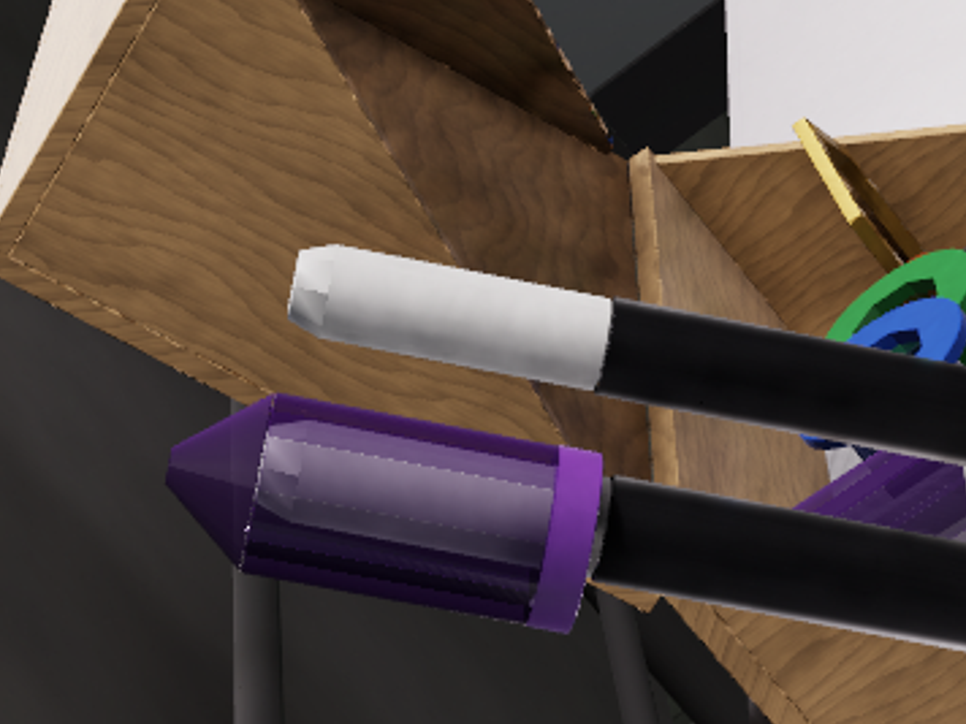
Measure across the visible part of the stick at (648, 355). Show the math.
Real span: about 1.7 cm
Opposite edges: (639, 403), (658, 306)
Span in pixels = sqrt((658 - 639)^2 + (403 - 306)^2) = 99 px
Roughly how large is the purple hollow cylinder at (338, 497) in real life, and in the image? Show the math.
Real span: about 6.7 cm
Opposite edges: (168, 465), (592, 545)
Span in pixels = sqrt((592 - 168)^2 + (545 - 465)^2) = 431 px
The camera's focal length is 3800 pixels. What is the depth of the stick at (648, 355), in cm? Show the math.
Depth = focal length * real span / span in pixels = 3800 * 1.7 / 99 = 65.3 cm
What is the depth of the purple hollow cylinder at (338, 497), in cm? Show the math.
Depth = focal length * real span / span in pixels = 3800 * 6.7 / 431 = 59.1 cm
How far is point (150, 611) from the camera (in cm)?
174.7
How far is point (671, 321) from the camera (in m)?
0.652
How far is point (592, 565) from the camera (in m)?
0.593
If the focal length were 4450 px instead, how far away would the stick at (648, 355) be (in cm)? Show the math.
Depth = focal length * real span / span in pixels = 4450 * 1.7 / 99 = 76.4 cm
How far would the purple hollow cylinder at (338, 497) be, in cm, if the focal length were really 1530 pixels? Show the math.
Depth = focal length * real span / span in pixels = 1530 * 6.7 / 431 = 23.8 cm
